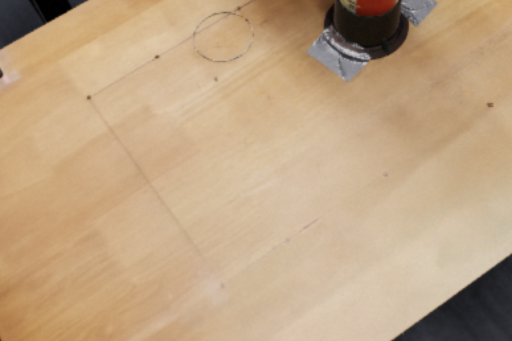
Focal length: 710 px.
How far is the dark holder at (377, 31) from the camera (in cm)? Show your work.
True size: about 10.6 cm
Opposite edges: (324, 19), (408, 23)
Size in the image = sqrt((408 - 324)^2 + (23 - 19)^2) = 84 px
Distance from the camera = focal length * true size / size in the image = 710 * 10.6 / 84 = 89.6 cm
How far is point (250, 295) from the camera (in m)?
0.75
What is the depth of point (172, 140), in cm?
85.4
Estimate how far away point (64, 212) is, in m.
0.82
